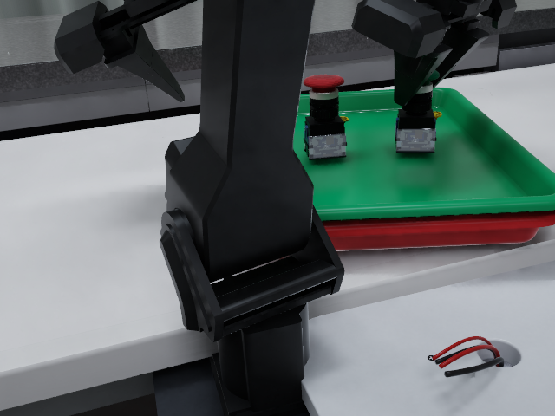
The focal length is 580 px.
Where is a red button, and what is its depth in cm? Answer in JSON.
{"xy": [320, 141], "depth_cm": 54.2}
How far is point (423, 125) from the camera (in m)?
0.538
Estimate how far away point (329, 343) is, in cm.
36.6
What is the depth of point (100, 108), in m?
0.818
